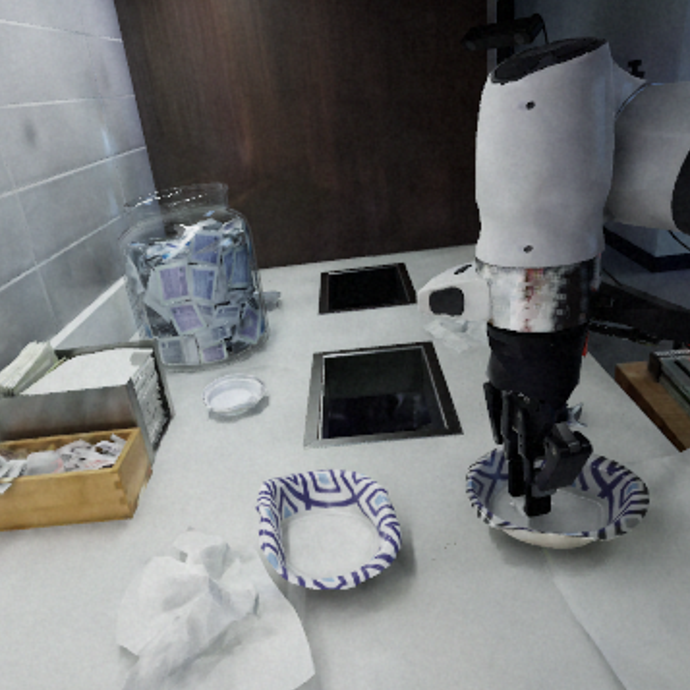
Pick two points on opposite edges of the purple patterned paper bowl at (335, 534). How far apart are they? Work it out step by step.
True size ≈ 12.0 cm
Edge pixels: (259, 537), (398, 522)
Size in pixels = sqrt((398 - 259)^2 + (537 - 522)^2) = 140 px
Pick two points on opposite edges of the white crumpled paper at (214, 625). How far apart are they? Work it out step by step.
True size ≈ 14.5 cm
Edge pixels: (122, 687), (274, 585)
Size in pixels = sqrt((274 - 122)^2 + (687 - 585)^2) = 183 px
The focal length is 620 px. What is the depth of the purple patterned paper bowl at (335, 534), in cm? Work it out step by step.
Depth = focal length * true size / size in pixels = 620 * 12.0 / 140 = 53.1 cm
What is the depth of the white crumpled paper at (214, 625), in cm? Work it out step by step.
Depth = focal length * true size / size in pixels = 620 * 14.5 / 183 = 49.1 cm
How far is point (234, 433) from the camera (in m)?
0.79
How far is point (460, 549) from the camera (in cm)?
54.8
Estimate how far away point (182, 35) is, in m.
1.27
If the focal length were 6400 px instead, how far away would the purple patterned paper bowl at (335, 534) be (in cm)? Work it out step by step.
Depth = focal length * true size / size in pixels = 6400 * 12.0 / 140 = 548.6 cm
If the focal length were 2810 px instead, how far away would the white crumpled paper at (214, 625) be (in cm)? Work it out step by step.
Depth = focal length * true size / size in pixels = 2810 * 14.5 / 183 = 222.7 cm
